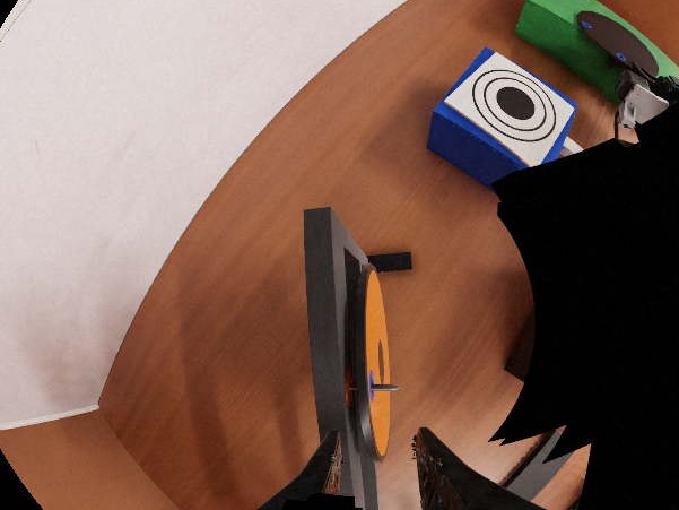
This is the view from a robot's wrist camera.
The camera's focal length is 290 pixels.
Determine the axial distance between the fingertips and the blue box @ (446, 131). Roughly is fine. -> around 0.23 m
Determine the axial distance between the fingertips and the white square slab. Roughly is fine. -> around 0.20 m
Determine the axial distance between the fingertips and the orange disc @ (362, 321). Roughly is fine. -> around 0.05 m
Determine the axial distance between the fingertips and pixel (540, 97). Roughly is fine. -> around 0.21 m
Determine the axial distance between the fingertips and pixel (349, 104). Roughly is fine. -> around 0.33 m
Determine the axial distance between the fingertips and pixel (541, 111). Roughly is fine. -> around 0.20 m
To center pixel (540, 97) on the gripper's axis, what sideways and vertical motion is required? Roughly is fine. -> right 0.20 m, up 0.21 m
